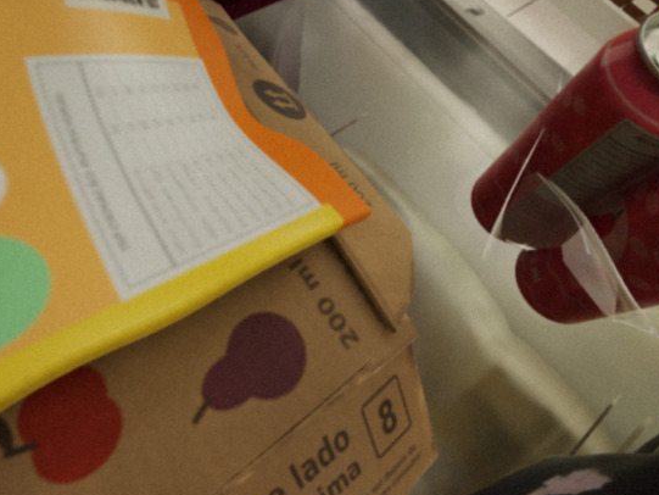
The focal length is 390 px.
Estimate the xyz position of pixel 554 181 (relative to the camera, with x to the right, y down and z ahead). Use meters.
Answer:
(0.129, -0.038, 0.225)

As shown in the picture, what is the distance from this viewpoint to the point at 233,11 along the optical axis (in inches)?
12.98

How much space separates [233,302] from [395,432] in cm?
7.9

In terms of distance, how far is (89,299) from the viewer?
8.6 centimetres

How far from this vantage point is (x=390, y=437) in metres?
0.150

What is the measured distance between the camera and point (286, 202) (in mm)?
115

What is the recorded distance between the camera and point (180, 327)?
0.139m

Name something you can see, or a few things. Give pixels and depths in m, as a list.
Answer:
- clear shrink wrap (545, 202): 0.224 m

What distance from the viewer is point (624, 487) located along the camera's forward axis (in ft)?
0.617

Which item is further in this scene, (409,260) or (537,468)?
(537,468)

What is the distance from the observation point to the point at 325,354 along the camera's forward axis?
0.142 m

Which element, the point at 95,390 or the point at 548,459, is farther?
the point at 548,459

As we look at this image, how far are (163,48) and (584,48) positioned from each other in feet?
6.918

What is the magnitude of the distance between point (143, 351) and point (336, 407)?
0.070 metres

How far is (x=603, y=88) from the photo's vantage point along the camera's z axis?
0.591 ft

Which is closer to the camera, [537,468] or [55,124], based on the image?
[55,124]

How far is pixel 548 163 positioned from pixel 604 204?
0.037 m

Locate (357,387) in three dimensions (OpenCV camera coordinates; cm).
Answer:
(1.0, 5.0, 14.1)
